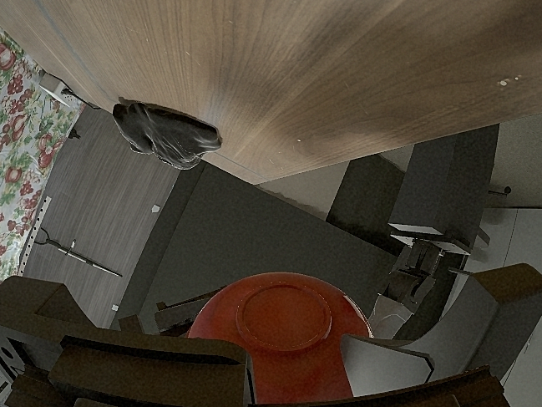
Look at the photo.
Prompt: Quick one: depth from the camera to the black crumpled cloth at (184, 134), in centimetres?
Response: 50.5 cm

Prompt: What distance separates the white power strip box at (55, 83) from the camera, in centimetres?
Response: 64.5 cm

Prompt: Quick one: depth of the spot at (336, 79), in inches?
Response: 8.3 in

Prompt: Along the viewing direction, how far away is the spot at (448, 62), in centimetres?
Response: 13.6 cm

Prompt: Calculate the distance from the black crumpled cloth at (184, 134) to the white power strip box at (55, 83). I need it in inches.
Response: 20.7 in

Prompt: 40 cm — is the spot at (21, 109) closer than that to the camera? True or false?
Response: false

